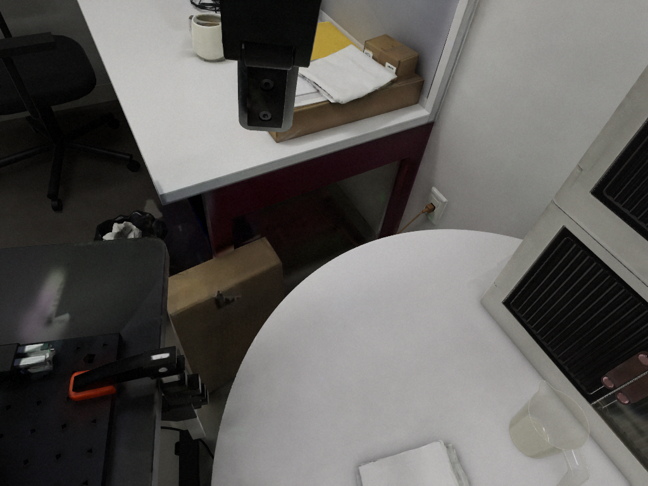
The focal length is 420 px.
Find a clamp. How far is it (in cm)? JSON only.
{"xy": [180, 390], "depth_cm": 45.2}
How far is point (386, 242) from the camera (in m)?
0.869
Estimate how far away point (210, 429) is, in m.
1.306
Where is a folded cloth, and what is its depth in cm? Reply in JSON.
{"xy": [347, 72], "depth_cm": 108.4}
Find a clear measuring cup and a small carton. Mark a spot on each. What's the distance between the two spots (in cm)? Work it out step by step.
Clear measuring cup: at (552, 415), depth ≈ 63.6 cm
Small carton: at (386, 44), depth ≈ 112.3 cm
Gap across the image ≈ 80.8 cm
Depth gap = 112.3 - 63.6 = 48.7 cm
Distance = sqrt(gap across the image^2 + depth gap^2) = sqrt(80.8^2 + 48.7^2) = 94.3 cm
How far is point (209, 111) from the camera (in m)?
1.089
